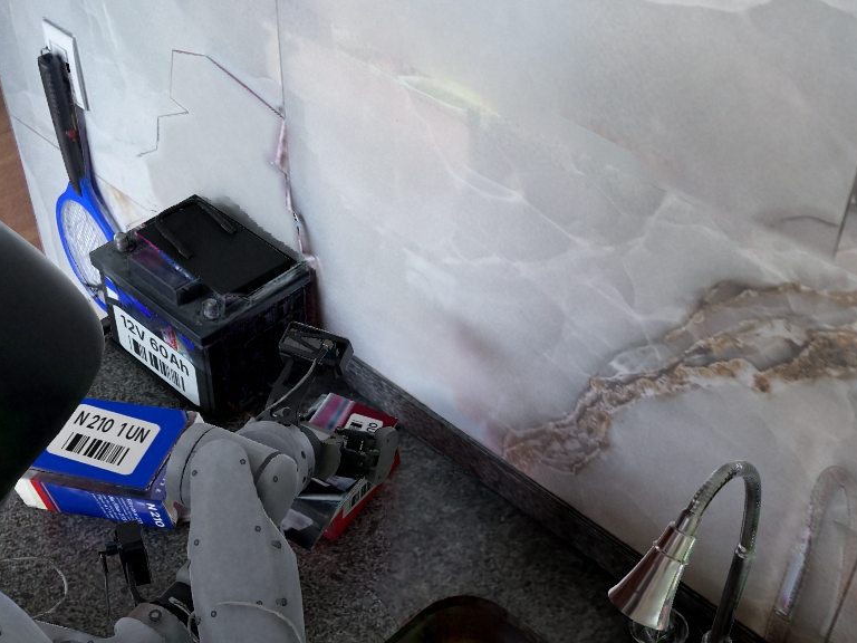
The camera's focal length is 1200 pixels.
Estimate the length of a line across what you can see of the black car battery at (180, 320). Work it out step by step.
Physical size: about 23.5 cm
Edge pixels: (141, 370), (252, 232)
Size in pixels = sqrt((252 - 141)^2 + (370 - 232)^2) = 177 px
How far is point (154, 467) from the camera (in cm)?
135.3
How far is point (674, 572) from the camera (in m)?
0.931
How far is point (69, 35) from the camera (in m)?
1.638
